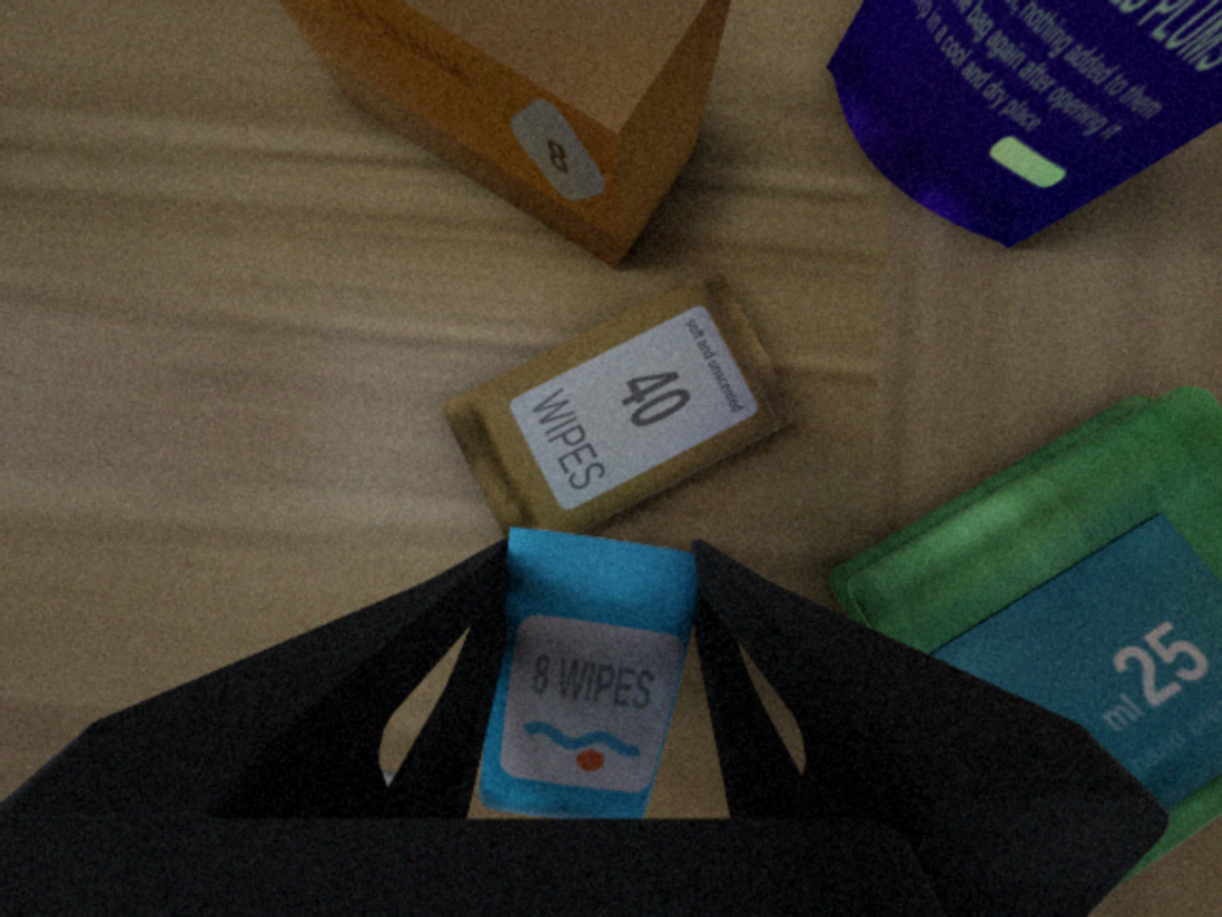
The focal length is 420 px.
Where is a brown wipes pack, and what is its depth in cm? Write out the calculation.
Pixel: (596, 411)
Edge pixels: (477, 484), (759, 343)
Size in the image = √((759 - 477)² + (484 - 343)²) = 315 px
Real size ≈ 13.4 cm
Depth = focal length · real size / size in the image = 420 · 13.4 / 315 = 17.9 cm
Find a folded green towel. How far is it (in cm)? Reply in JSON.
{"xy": [1091, 491], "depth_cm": 16.2}
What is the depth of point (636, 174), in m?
0.152
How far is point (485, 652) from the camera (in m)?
0.092
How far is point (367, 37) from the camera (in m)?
0.147
